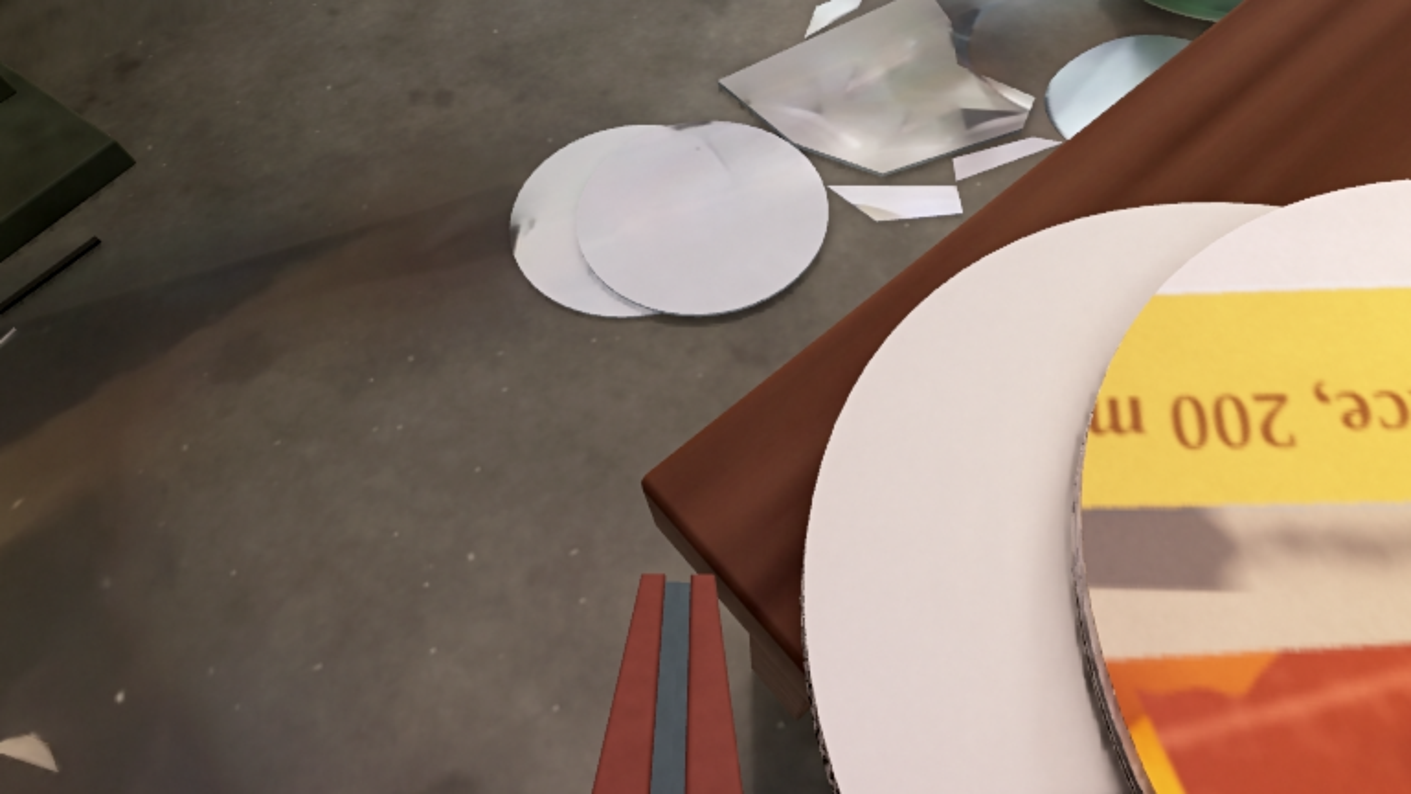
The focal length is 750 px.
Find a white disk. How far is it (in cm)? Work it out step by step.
Pixel: (757, 193)
Edges: (576, 218), (828, 218)
Span in pixels = 828 − 576 = 252 px
Actual span ≈ 20.3 cm
Distance from the camera = focal length × actual span / span in pixels = 750 × 20.3 / 252 = 60.4 cm
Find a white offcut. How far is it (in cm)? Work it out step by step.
Pixel: (897, 203)
Edges: (851, 204), (960, 204)
Span in pixels = 960 − 851 = 109 px
Actual span ≈ 8.7 cm
Distance from the camera = focal length × actual span / span in pixels = 750 × 8.7 / 109 = 59.9 cm
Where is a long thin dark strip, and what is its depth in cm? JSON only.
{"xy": [48, 274], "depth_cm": 62.1}
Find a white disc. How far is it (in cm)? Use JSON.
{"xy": [1123, 737], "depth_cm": 12.7}
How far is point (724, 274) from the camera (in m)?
0.576
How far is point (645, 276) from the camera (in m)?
0.580
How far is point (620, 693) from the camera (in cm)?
10.9
